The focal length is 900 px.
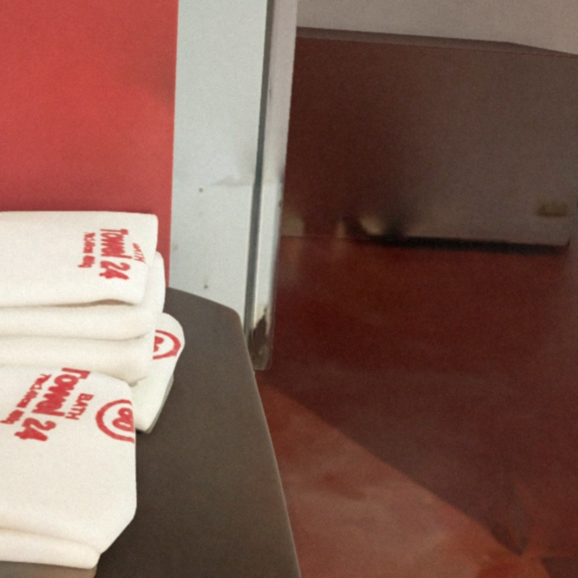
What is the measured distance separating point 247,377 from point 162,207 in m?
0.361

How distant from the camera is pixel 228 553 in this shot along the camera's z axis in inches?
33.72

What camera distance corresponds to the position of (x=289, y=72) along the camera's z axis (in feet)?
7.157

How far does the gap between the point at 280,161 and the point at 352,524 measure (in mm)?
899

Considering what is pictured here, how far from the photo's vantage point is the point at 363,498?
199.3cm

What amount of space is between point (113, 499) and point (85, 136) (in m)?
0.796

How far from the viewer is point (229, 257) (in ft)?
7.581

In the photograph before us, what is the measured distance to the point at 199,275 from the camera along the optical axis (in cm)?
231.5

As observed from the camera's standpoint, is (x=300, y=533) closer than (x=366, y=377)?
Yes

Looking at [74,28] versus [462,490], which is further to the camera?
[462,490]

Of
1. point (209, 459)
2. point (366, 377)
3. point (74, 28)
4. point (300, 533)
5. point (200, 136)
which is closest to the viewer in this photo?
point (209, 459)

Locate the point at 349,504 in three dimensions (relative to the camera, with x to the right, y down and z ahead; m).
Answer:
(0.133, 0.470, 1.968)

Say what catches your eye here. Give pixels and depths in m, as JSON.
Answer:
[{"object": "folded white towel", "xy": [86, 261], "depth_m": 1.054}]

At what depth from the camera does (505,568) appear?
5.862 feet

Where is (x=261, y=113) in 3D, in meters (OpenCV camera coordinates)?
(-0.068, -0.431, 2.215)

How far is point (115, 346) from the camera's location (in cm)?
101.2

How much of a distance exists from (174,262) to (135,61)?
0.928m

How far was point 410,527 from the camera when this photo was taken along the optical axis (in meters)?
1.898
